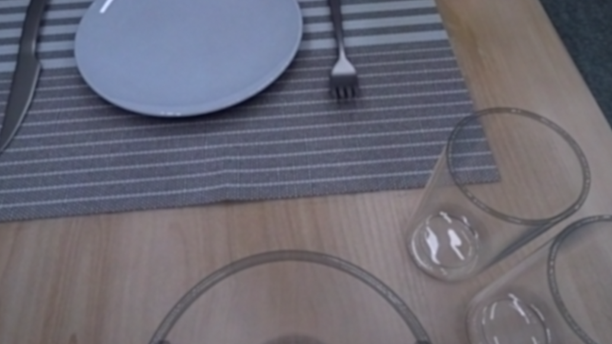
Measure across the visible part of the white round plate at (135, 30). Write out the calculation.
Actual size ~ 20.2 cm
Opposite edges: (74, 55), (301, 17)
Apparent size = sqrt((301 - 74)**2 + (55 - 17)**2) = 230 px
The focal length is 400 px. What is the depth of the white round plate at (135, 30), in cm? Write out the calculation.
Distance = focal length * actual size / apparent size = 400 * 20.2 / 230 = 35.1 cm
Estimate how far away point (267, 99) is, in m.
0.341
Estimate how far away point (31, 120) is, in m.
0.336
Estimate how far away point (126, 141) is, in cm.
32.4
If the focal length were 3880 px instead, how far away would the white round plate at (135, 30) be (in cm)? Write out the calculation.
Distance = focal length * actual size / apparent size = 3880 * 20.2 / 230 = 340.8 cm
